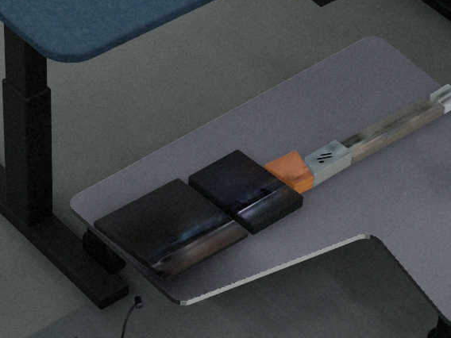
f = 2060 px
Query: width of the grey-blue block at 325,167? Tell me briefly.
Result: Around 0.06 m across.
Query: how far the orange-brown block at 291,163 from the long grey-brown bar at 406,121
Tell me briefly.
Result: Straight line: 0.27 m.
